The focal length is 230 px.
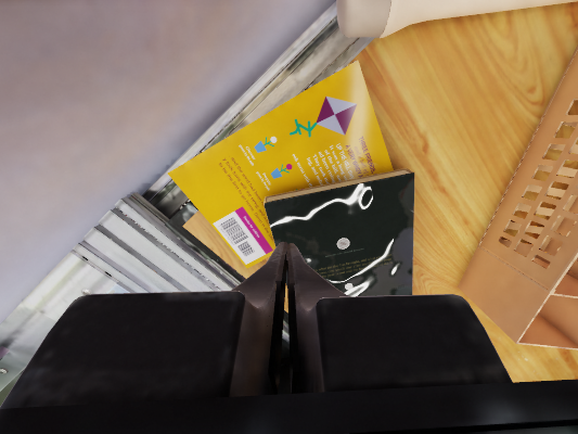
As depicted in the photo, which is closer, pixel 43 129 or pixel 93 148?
pixel 43 129

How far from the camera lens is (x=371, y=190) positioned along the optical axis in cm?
22.1

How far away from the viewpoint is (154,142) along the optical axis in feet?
0.676

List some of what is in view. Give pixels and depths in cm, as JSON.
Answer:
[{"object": "yellow book", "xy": [220, 177], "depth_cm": 23.4}, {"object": "orange file organizer", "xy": [503, 279], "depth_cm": 23.6}]

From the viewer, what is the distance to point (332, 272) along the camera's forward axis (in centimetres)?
26.1

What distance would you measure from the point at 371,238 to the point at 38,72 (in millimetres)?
244

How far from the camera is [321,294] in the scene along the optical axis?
0.069 metres

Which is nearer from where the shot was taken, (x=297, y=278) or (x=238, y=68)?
(x=297, y=278)

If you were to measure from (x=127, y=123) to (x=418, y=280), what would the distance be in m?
0.338

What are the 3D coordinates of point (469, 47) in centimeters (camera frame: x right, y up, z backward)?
(17.0, 15.8, -20.4)

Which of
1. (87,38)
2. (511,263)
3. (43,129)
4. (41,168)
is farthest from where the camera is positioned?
(511,263)

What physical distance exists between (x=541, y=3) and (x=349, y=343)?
12.46 inches

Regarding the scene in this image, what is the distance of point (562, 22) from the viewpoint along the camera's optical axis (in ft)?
0.635

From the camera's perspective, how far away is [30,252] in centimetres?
20.7

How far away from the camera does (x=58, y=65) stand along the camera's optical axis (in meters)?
0.086

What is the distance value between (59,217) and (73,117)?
0.118 meters

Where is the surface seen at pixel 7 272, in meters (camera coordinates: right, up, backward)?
(-0.221, -0.045, -0.206)

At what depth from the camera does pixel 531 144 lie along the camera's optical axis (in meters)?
0.227
